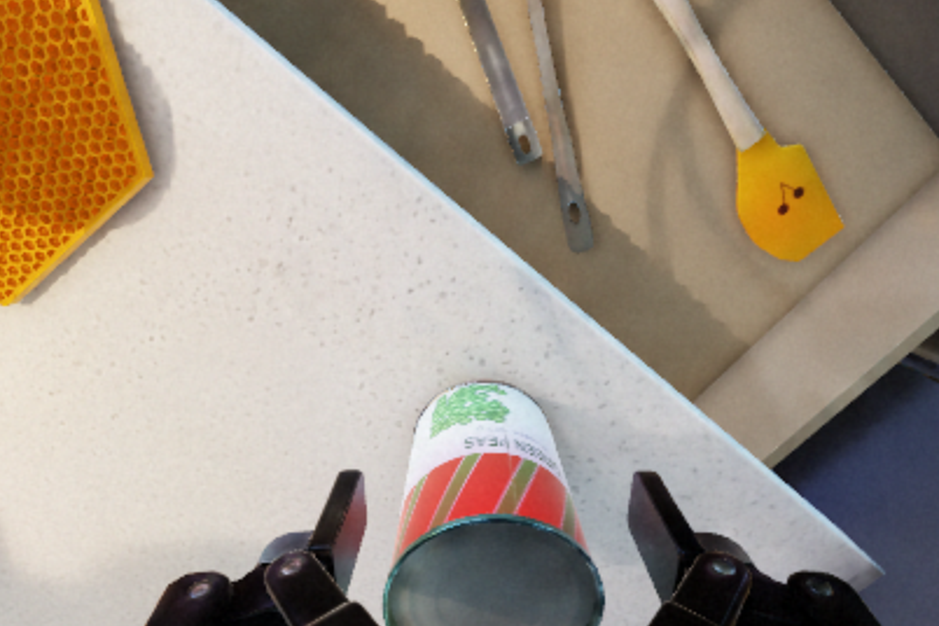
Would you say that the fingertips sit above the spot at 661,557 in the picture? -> yes
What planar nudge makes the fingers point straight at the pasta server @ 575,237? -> right by 0.078 metres, up by 0.039 metres
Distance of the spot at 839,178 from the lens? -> 0.409 metres
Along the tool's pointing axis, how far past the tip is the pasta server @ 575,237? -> 0.282 metres
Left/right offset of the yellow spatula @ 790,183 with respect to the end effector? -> right by 0.243 metres
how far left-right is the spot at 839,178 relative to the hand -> right by 0.287 metres
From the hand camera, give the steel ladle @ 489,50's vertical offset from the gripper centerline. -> up by 0.172 metres
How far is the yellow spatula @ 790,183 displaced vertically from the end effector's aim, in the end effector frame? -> up by 0.081 metres
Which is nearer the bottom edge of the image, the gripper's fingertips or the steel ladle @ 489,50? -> the gripper's fingertips
